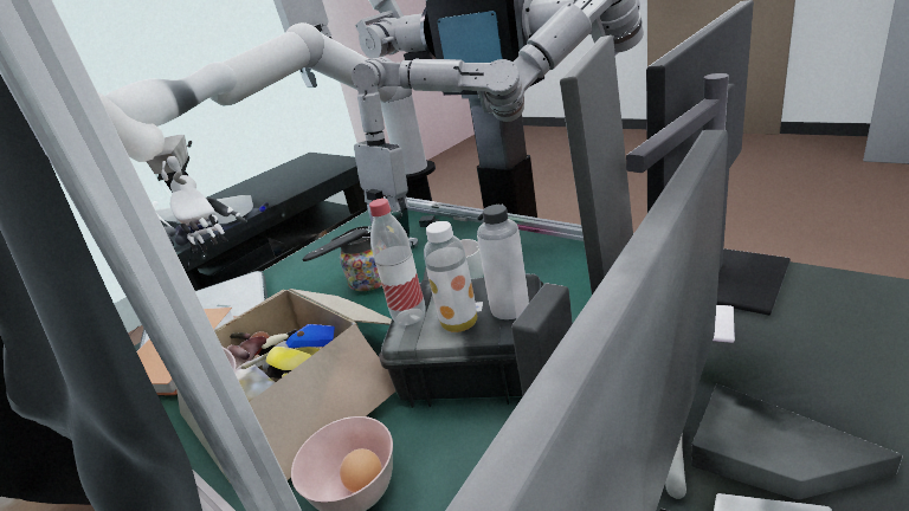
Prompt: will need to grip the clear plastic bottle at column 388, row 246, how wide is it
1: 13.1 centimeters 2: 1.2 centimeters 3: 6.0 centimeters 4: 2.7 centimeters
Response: 3

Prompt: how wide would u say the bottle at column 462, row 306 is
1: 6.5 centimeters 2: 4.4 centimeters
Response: 1

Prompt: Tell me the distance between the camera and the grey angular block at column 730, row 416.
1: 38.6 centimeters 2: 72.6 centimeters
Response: 2

